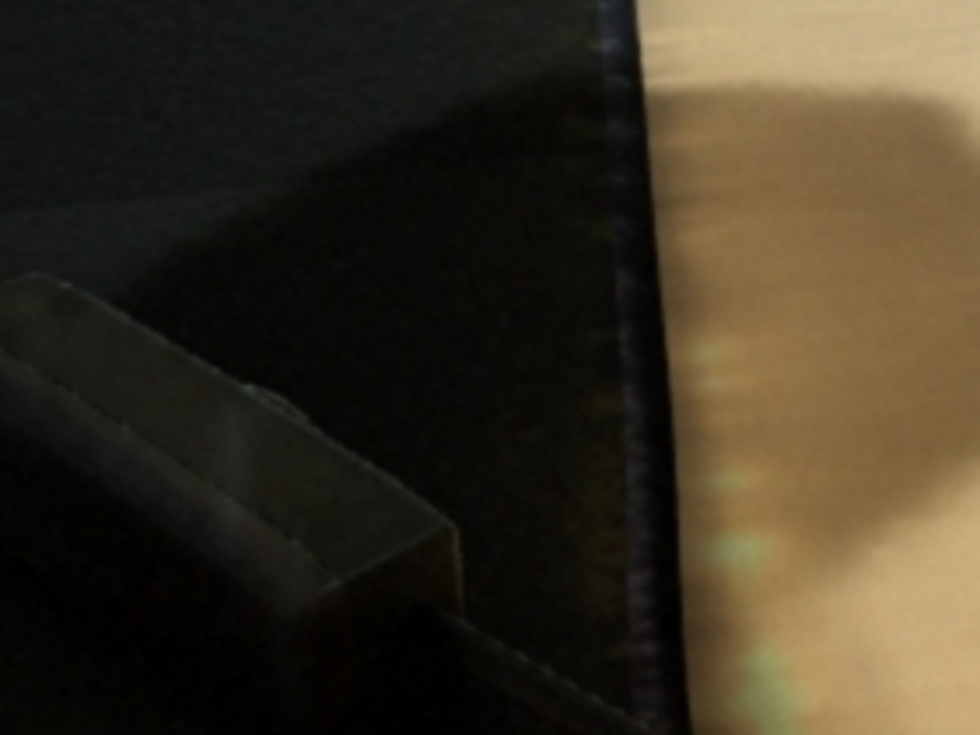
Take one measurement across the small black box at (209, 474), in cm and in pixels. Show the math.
Real span ≈ 2.3 cm
Endpoints: (105, 618), (269, 392)
Span in the image = √((269 − 105)² + (618 − 392)²) = 279 px
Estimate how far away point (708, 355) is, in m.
0.25
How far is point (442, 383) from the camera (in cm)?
23.9
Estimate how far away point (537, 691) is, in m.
0.18
